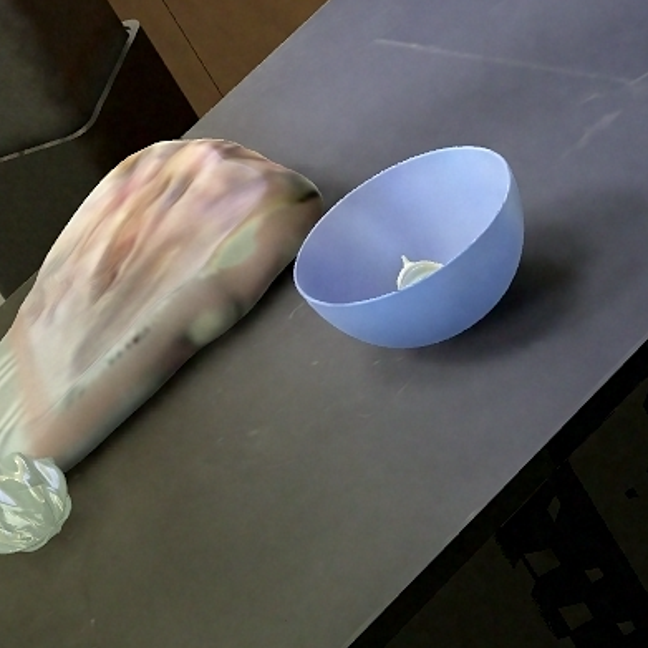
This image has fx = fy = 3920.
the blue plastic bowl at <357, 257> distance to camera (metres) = 2.48
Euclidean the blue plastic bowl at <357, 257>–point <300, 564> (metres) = 0.26
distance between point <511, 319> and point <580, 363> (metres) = 0.09
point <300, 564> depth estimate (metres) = 2.31
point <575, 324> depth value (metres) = 2.37
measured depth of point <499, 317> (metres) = 2.42
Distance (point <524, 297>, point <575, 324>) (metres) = 0.06
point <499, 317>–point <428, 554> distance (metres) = 0.22
